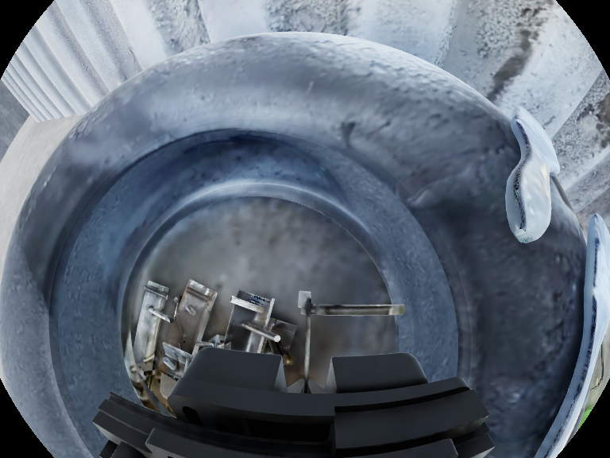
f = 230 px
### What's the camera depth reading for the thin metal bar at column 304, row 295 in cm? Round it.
15 cm

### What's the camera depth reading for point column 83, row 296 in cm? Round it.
28 cm

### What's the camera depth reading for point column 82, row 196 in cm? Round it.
17 cm

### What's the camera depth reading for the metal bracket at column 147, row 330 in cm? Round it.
28 cm

